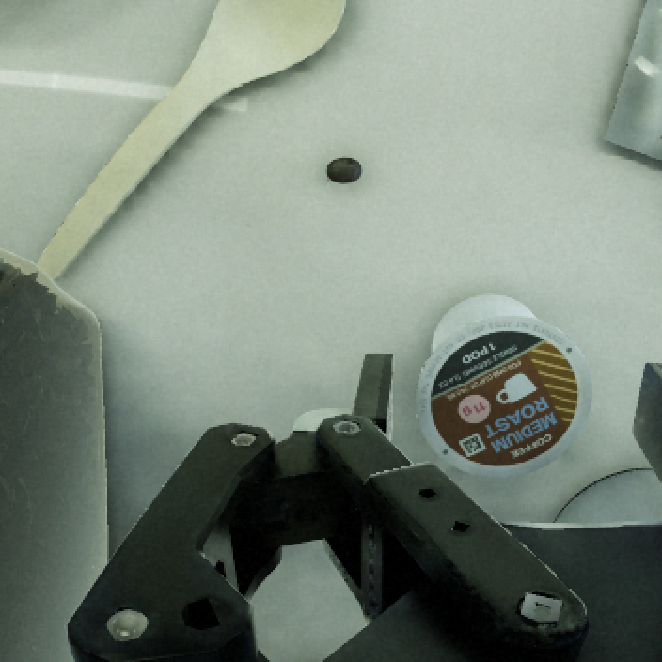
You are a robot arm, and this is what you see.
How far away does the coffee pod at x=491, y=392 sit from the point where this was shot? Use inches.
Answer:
I'd estimate 7.0 inches.
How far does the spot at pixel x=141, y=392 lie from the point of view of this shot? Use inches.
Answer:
Estimated at 9.5 inches.
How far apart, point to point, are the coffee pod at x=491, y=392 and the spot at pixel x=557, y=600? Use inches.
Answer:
It's about 4.3 inches.
